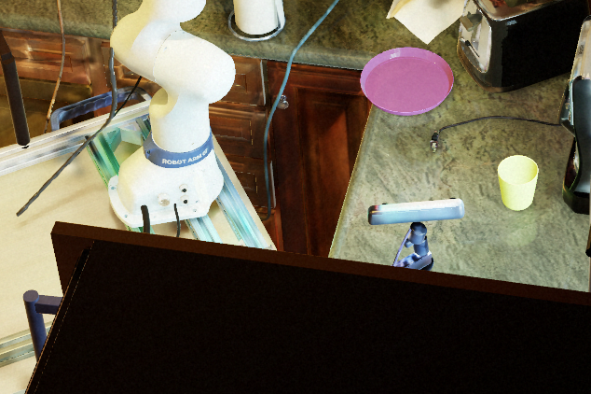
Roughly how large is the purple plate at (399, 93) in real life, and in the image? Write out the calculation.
Actual size ≈ 18.5 cm
Edge pixels: (360, 81), (453, 81)
Apparent size = 453 − 360 = 93 px
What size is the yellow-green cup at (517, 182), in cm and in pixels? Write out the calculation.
Actual size ≈ 10.3 cm
Edge pixels: (517, 154), (517, 210)
Apparent size = 210 − 154 = 56 px
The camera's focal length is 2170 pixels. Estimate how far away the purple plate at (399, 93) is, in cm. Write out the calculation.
Depth = focal length × actual size ÷ apparent size = 2170 × 18.5 ÷ 93 = 431.7 cm
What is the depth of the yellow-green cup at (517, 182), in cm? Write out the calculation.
Depth = focal length × actual size ÷ apparent size = 2170 × 10.3 ÷ 56 = 399.1 cm
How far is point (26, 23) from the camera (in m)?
4.550
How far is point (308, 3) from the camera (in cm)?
453.3
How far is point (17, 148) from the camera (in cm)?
433.4
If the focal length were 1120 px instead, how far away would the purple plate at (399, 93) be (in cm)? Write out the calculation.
Depth = focal length × actual size ÷ apparent size = 1120 × 18.5 ÷ 93 = 222.8 cm
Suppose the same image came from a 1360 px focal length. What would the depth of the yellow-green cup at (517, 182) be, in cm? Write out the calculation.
Depth = focal length × actual size ÷ apparent size = 1360 × 10.3 ÷ 56 = 250.1 cm
